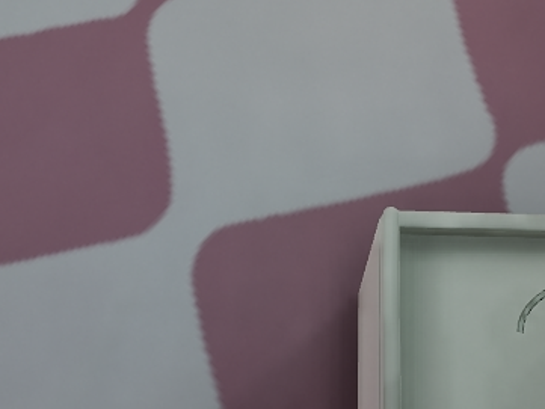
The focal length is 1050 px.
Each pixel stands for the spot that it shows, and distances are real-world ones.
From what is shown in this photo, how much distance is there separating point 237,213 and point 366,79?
5.3 cm

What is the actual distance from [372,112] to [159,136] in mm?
59

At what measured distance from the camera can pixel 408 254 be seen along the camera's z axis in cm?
20.9

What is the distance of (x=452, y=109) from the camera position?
0.292 meters

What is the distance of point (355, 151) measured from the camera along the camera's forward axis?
0.946 ft

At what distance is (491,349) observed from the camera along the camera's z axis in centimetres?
20.3

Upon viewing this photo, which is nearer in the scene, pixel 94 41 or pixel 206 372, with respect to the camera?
pixel 206 372

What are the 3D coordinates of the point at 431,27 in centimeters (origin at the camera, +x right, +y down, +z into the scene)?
(4.6, -5.1, 29.9)

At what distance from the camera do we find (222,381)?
271 mm

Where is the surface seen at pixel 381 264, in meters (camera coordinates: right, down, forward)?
(0.021, 0.012, 0.205)

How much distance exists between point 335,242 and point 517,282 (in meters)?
0.080

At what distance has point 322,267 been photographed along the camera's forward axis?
0.279 metres

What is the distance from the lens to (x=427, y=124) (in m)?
0.290

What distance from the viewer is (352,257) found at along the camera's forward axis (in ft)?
0.917

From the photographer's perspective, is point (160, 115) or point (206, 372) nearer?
point (206, 372)

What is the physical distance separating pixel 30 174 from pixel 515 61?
0.455 ft

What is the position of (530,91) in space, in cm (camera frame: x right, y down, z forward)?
(7.3, -3.2, 29.3)

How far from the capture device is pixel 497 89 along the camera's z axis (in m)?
0.293
